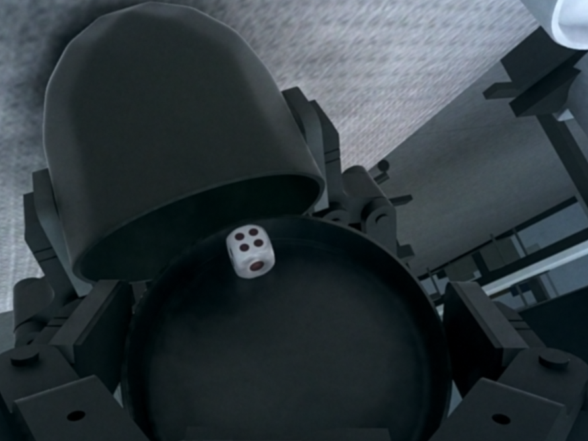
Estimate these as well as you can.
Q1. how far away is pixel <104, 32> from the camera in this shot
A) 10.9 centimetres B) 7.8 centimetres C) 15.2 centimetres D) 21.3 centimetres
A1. C) 15.2 centimetres

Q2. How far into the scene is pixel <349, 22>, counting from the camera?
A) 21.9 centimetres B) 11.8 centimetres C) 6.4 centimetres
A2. A) 21.9 centimetres

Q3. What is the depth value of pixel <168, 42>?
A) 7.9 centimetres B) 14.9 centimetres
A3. B) 14.9 centimetres

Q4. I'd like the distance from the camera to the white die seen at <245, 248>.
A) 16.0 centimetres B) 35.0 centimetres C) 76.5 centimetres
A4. A) 16.0 centimetres

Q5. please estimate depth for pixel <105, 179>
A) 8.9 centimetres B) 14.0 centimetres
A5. B) 14.0 centimetres

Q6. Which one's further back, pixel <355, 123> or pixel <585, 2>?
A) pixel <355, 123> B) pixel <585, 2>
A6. A) pixel <355, 123>

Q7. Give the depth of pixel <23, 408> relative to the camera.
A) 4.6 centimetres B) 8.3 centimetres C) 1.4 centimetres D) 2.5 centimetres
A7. B) 8.3 centimetres

